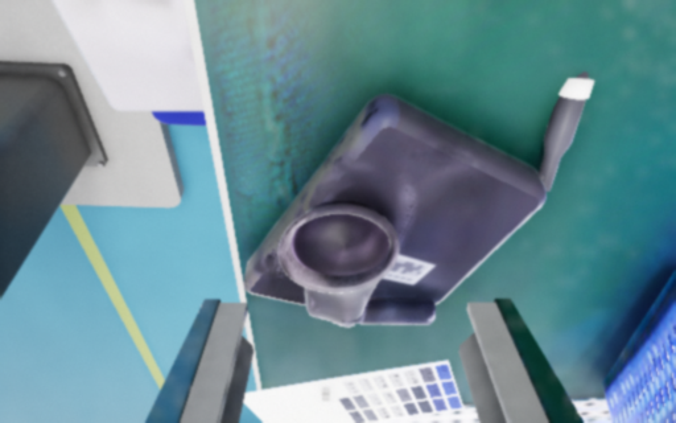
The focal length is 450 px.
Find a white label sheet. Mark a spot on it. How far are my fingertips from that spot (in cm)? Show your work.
Where the fingertips would meet: pixel (356, 311), depth ~ 13.4 cm
White label sheet: pixel (362, 398), depth ~ 34.4 cm
Forward = object depth - fingertip depth = 34.4 - 13.4 = 21.0 cm
Right of the fingertips ~ 1.3 cm
Down from the fingertips ~ 11.3 cm
Distance = sqrt(forward**2 + right**2 + down**2) = sqrt(21.0**2 + 1.3**2 + 11.3**2) = 23.9 cm
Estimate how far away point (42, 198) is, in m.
0.665
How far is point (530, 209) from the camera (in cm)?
17.6
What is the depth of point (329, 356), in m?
0.301
